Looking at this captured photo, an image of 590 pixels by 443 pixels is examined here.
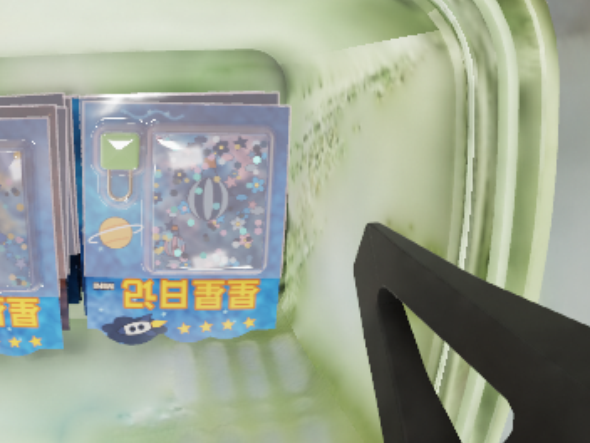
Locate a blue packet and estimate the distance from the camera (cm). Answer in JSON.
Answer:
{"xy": [191, 250], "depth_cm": 25.8}

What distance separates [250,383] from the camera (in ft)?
0.936

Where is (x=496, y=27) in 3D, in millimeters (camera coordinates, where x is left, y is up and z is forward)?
(-60, 52, 149)

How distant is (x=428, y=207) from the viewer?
0.628ft

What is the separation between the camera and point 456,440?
10.5 centimetres

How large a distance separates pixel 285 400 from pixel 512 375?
0.702 ft

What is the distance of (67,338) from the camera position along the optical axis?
0.302 meters

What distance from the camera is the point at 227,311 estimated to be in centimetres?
28.2

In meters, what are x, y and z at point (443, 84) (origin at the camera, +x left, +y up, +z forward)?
(-0.049, 0.042, 0.172)

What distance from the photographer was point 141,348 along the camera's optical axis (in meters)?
0.303

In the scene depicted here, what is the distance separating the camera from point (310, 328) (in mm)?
300

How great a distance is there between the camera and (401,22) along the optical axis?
0.570ft
